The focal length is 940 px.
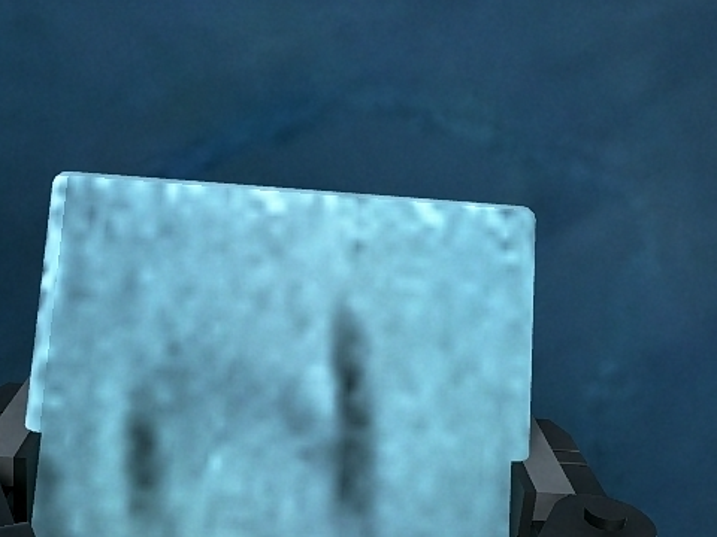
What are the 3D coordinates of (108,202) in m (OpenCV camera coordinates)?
(-0.034, -0.009, 0.127)

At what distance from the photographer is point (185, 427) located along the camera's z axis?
0.12m

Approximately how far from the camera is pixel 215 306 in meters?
0.13

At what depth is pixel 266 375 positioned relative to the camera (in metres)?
0.13

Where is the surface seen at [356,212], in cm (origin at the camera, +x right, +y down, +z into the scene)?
(0.0, -0.8, 13.1)

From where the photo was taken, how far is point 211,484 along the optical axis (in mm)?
123

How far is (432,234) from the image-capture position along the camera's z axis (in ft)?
0.43

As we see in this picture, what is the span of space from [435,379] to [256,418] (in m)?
0.03

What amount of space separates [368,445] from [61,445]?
4.0 cm

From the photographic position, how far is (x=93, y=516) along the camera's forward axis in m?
0.12

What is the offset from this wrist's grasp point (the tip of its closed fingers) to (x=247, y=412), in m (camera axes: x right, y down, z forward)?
(-0.002, -0.007, -0.030)

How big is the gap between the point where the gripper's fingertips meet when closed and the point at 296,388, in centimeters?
3.1

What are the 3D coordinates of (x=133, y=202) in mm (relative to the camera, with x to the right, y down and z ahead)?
(-31, -9, 128)

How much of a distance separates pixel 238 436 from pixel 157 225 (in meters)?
0.03

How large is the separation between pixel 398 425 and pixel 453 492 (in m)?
0.01

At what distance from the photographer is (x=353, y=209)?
131mm

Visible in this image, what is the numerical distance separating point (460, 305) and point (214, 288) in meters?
0.03

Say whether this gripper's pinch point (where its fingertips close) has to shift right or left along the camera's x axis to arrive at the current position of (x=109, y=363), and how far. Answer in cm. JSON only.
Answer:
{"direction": "left", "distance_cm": 2.0}

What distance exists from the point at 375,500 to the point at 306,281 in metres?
0.03

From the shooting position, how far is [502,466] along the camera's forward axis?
5.00 inches

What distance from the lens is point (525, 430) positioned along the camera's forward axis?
0.13 m
